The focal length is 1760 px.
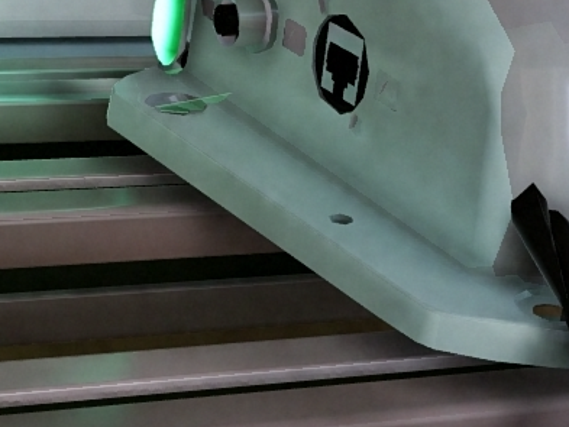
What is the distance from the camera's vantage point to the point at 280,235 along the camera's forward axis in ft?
1.346

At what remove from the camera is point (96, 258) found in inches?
17.48

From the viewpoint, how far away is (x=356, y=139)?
0.420m

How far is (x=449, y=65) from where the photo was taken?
38.8 cm

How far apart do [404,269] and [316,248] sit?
24 millimetres

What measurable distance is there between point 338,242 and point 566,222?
0.051 meters

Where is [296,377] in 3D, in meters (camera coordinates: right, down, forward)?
(0.002, 0.035, 0.374)

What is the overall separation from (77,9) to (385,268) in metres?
0.272

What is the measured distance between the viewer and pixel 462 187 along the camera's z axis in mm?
388

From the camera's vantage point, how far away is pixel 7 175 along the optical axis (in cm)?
45.3

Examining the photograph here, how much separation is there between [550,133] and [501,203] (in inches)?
0.71

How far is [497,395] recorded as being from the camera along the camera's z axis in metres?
0.372

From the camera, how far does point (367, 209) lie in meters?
0.414

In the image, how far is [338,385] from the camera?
0.368 meters

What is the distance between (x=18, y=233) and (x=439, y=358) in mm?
113

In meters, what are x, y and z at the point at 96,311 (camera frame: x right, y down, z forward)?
(-0.048, 0.025, 0.450)

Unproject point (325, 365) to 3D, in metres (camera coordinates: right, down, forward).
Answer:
(0.009, 0.033, 0.376)

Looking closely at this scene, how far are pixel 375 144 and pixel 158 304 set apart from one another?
3.14 inches
